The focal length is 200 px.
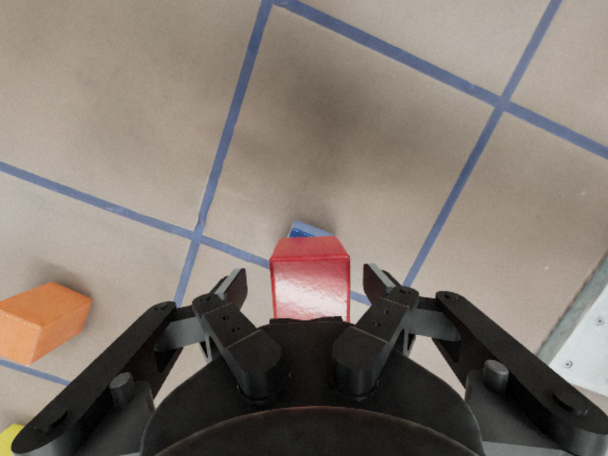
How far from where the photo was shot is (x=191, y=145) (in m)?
0.201

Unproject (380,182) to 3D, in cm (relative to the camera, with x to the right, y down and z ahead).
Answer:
(7.9, -4.8, 21.0)

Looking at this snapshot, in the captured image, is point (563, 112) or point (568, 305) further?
point (568, 305)

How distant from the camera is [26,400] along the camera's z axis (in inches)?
10.23

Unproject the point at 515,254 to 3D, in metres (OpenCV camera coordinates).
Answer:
(0.234, 0.029, 0.227)

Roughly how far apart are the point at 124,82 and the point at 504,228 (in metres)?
0.413

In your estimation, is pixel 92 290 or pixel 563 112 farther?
pixel 92 290

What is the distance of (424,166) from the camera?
20.8 centimetres

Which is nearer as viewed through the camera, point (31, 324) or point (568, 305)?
point (31, 324)

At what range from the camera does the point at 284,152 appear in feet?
0.667

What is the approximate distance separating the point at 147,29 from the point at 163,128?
0.085m

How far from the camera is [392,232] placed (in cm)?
22.1

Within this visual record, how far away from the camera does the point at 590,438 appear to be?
44 mm

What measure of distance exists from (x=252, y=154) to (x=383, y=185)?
13.9 cm

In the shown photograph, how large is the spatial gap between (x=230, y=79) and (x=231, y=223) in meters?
0.140

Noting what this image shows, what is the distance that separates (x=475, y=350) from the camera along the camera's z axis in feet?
0.234

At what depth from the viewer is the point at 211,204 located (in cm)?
21.3
